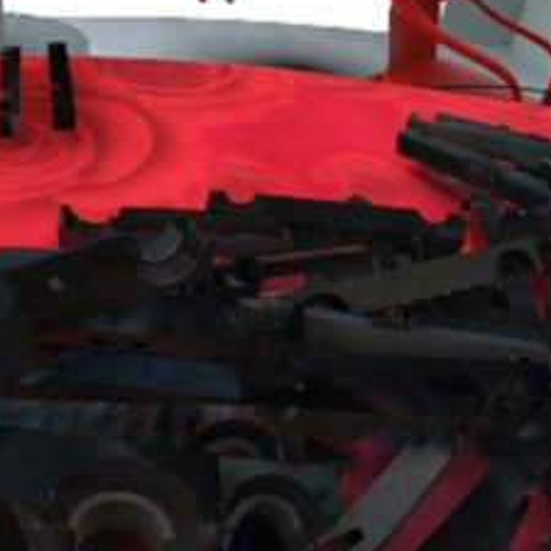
> quick q: the long black plastic housing at x=59, y=72 under 200 centimeters from the cam? Return JSON.
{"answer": true}
> Pixel x=530, y=265 and the long black plastic housing at x=59, y=72: distance, in cm? Return JSON.
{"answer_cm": 56.2}
> Find the depth of pixel x=530, y=265. Answer in cm. Return JSON.
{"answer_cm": 46.1}
